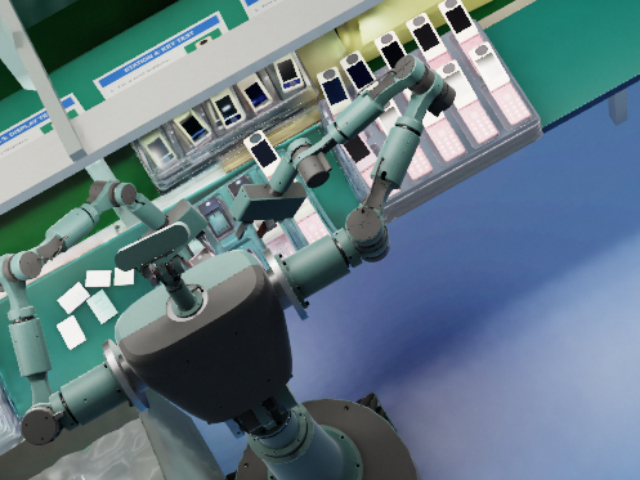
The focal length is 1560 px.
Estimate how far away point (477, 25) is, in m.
3.67
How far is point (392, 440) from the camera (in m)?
4.01
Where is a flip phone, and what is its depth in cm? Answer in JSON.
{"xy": [486, 66], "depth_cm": 361.2}
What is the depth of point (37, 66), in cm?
299.2
